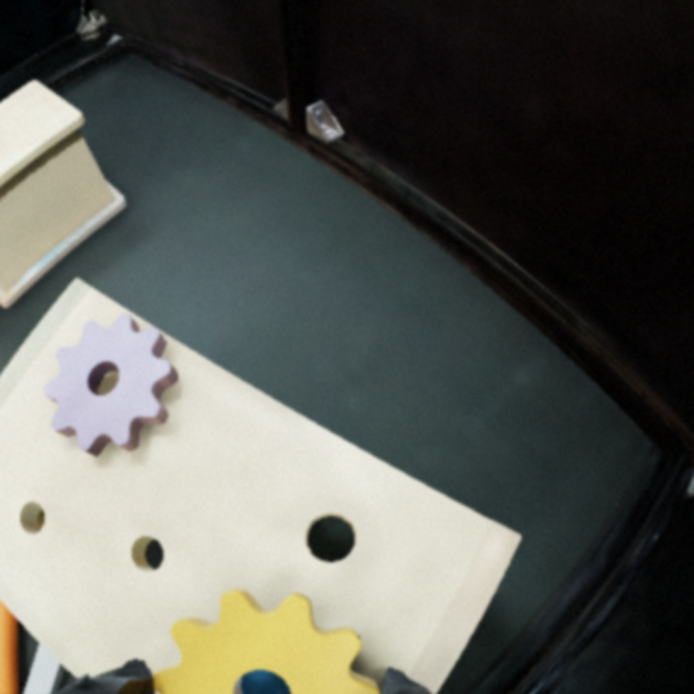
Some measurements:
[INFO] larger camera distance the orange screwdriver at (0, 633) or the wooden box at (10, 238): The wooden box.
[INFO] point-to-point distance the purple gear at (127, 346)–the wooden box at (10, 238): 10.1 inches.
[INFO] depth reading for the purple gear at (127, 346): 5.8 inches.
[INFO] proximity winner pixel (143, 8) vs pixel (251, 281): Pixel (251, 281).
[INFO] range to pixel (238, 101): 16.4 inches.
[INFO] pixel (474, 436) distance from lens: 10.8 inches.
